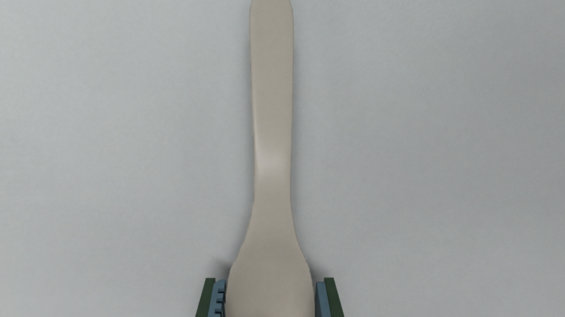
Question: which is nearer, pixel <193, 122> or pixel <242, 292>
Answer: pixel <242, 292>

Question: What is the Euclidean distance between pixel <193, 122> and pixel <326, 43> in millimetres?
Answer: 75 millimetres

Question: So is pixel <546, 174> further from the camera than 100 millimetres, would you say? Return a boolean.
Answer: true

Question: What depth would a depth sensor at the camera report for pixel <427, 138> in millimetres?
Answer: 162 millimetres

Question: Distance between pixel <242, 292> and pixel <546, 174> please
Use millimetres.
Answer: 158 millimetres

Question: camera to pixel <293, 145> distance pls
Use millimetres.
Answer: 157 millimetres

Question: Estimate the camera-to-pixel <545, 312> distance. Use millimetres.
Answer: 169 millimetres

